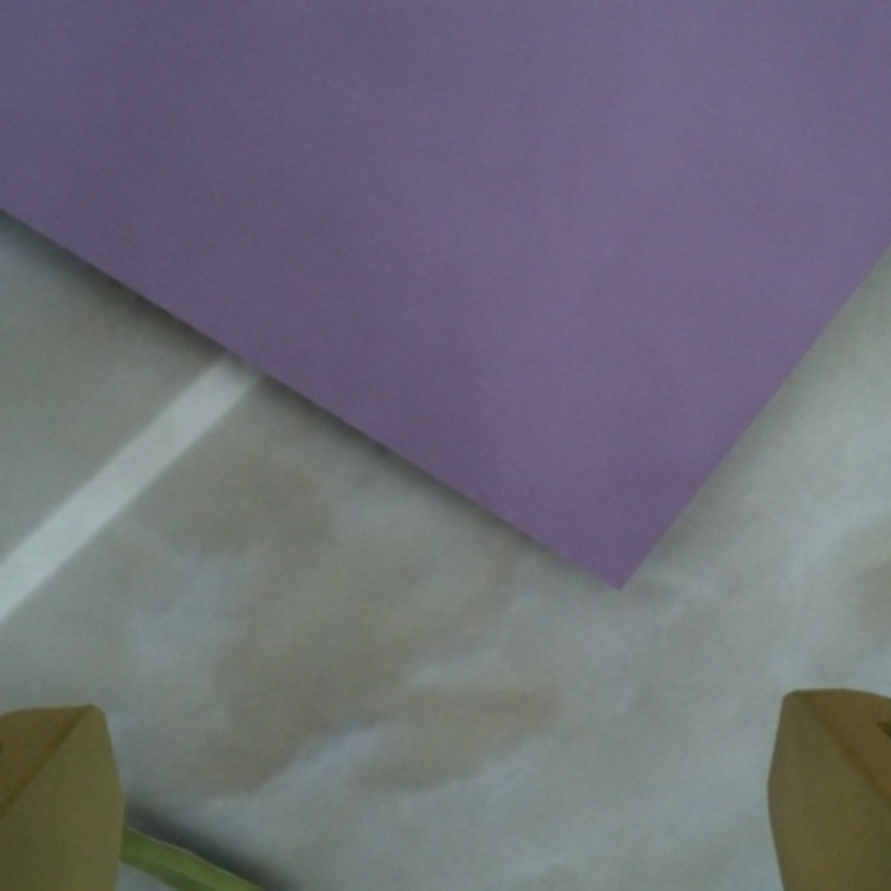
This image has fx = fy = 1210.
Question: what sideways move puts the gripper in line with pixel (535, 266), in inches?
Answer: Right: 0.4 in.

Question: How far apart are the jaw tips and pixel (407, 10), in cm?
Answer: 8.4 cm.

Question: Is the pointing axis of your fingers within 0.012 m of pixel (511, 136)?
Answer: No.

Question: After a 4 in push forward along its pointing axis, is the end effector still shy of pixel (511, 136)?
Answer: No.

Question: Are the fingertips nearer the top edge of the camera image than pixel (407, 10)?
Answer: No.

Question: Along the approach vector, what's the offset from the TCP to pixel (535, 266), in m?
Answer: 0.068 m.

